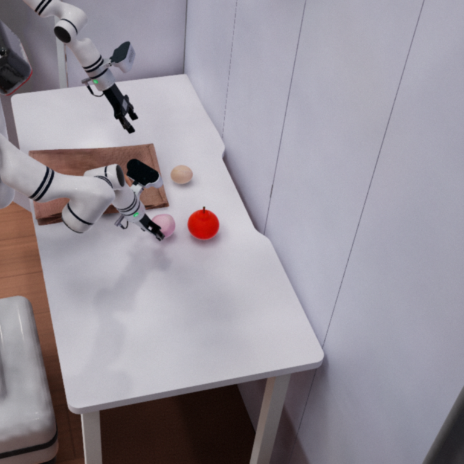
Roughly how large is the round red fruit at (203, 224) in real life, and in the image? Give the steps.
Actual size: about 8.3 cm
Edge pixels: (194, 211), (212, 237)
Size in pixels = sqrt((212 - 194)^2 + (237 - 211)^2) = 32 px
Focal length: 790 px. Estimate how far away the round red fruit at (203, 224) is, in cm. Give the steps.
Distance = focal length * actual size / size in pixels = 790 * 8.3 / 32 = 204.9 cm
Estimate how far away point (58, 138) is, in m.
2.378
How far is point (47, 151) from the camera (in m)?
2.263
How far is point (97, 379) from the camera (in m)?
1.766
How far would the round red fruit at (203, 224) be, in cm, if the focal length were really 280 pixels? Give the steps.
Distance = focal length * actual size / size in pixels = 280 * 8.3 / 32 = 72.6 cm
